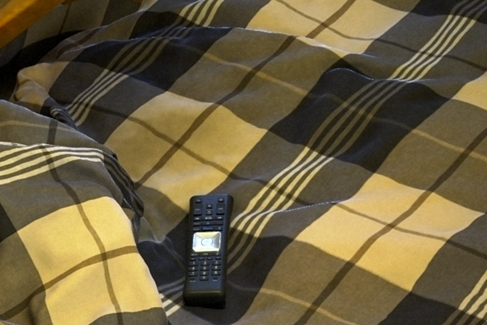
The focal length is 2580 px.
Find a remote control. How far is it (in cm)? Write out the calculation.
Location: (209, 211)
Edge pixels: (187, 247), (227, 250)
Span in pixels = √((227 - 187)² + (250 - 247)²) = 40 px
Physical span ≈ 4.7 cm
Depth = focal length · physical span / span in pixels = 2580 · 4.7 / 40 = 303.1 cm
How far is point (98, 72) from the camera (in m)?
3.263
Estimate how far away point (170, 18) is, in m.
3.337
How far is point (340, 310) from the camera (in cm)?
290.1
